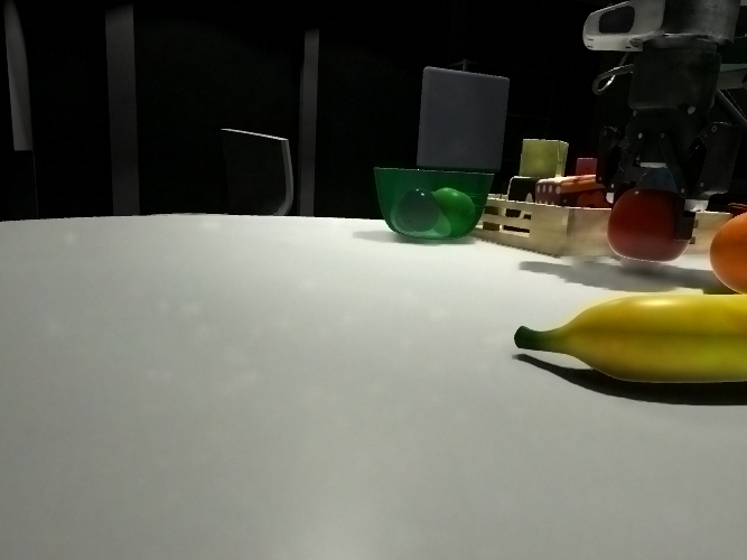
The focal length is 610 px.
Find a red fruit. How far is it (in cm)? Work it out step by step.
Pixel: (651, 239)
Edge pixels: (648, 188), (648, 260)
Size in pixels = 260 − 188 = 72 px
Actual size ≈ 6.9 cm
Depth = focal length × actual size ÷ size in pixels = 610 × 6.9 ÷ 72 = 58.5 cm
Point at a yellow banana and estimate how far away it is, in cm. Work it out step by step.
Pixel: (664, 327)
Edge pixels: (687, 294), (688, 382)
Size in pixels = √((688 − 687)² + (382 − 294)²) = 88 px
Actual size ≈ 3.7 cm
Depth = focal length × actual size ÷ size in pixels = 610 × 3.7 ÷ 88 = 25.6 cm
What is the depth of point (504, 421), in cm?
21.3
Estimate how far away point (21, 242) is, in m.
0.55
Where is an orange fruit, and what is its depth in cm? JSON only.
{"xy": [738, 246], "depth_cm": 46.9}
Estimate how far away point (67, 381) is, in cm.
22.5
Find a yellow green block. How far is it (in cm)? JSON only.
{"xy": [544, 161], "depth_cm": 86.2}
